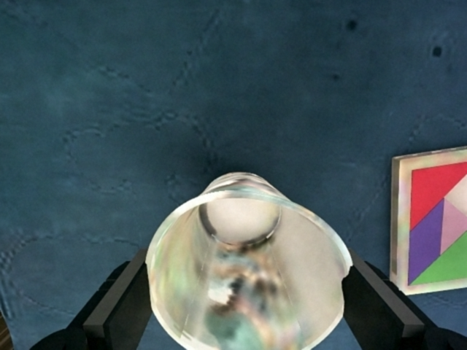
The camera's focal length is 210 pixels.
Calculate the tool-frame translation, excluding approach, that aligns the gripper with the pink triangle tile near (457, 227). Right by 172 mm, then down by 18 mm.
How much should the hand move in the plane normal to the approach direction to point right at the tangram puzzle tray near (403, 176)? Right by 121 mm, then up by 24 mm.
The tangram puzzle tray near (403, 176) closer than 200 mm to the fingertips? Yes.
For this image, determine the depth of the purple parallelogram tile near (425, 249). 167 mm.
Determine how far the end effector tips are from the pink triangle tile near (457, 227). 185 mm.
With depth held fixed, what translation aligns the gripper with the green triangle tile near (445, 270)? Right by 170 mm, then down by 57 mm.
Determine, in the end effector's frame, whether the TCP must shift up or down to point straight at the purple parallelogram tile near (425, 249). Down.
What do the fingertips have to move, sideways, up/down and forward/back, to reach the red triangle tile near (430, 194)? Right by 144 mm, then up by 10 mm, then forward by 68 mm.
